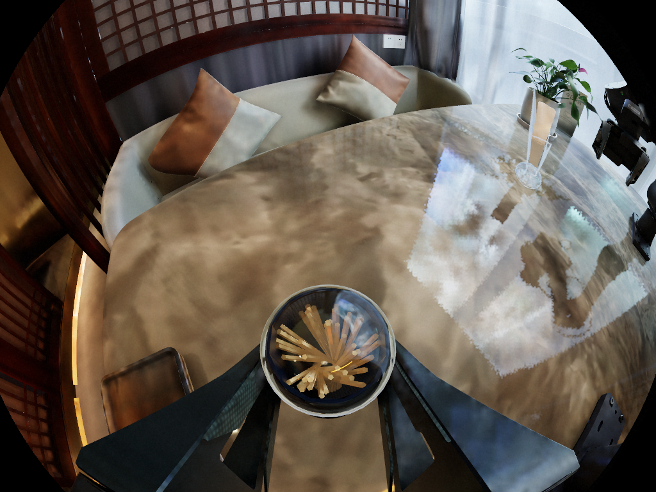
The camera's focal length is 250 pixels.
I need to know which is nearer the camera, the potted plant seen at [544, 95] or the clear napkin holder seen at [539, 150]. Answer in a sentence. Of the potted plant seen at [544, 95] and the clear napkin holder seen at [539, 150], the lower depth value goes to the clear napkin holder.
Estimate how far from the lens the point at [226, 158] is. (in inches) Answer in a sentence. The distance from the camera to the point at [226, 158] comes out to 33.1 inches.
Is it the case that the point at [569, 135] is closer to the camera than the point at [367, 67]? Answer yes or no. Yes
The point at [362, 116]: how much farther than the point at [407, 380] in inches? Answer in a sentence. The point at [362, 116] is more remote from the camera than the point at [407, 380] by 39.1 inches.
Could you estimate how far the point at [222, 100] is from the camera in inches? Answer in a sentence. The range from the camera to the point at [222, 100] is 29.8 inches.
In the actual world, the potted plant seen at [544, 95] is how far from the clear napkin holder seen at [539, 150] in inches? Answer in a sentence. The potted plant seen at [544, 95] and the clear napkin holder seen at [539, 150] are 18.8 inches apart.
What's the depth of the point at [269, 414] in this frame in inches? Answer in a sentence. The image puts the point at [269, 414] at a depth of 3.0 inches.
Tell me how far it is between the point at [226, 158] and the point at [269, 414]. (in inches) Answer in a sentence. Taking depth into account, the point at [226, 158] and the point at [269, 414] are 36.7 inches apart.
